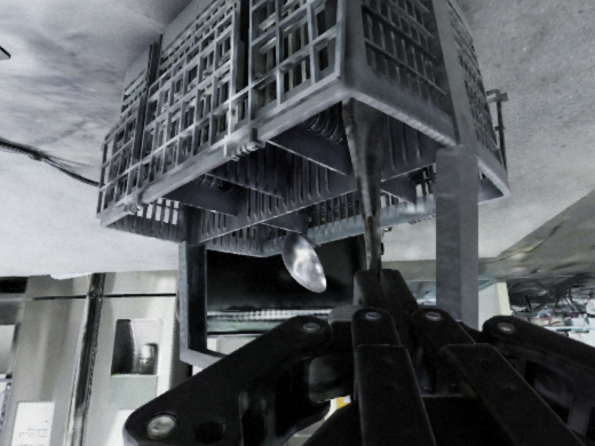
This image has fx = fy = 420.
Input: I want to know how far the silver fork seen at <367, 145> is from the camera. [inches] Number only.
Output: 7.4
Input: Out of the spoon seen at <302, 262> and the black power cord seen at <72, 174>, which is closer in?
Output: spoon
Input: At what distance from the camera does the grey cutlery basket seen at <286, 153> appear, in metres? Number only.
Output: 0.271
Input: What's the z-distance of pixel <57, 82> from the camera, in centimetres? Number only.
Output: 32.8
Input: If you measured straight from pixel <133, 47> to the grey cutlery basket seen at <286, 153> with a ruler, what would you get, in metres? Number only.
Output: 0.133
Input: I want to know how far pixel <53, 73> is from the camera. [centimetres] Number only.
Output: 31.7
